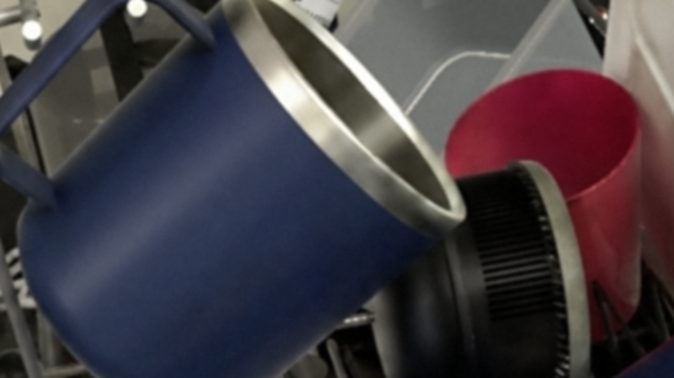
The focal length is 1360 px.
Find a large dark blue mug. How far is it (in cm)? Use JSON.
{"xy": [255, 244], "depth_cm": 34.9}
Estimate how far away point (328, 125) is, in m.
0.333
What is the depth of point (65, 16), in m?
0.778
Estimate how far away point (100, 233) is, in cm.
36.3
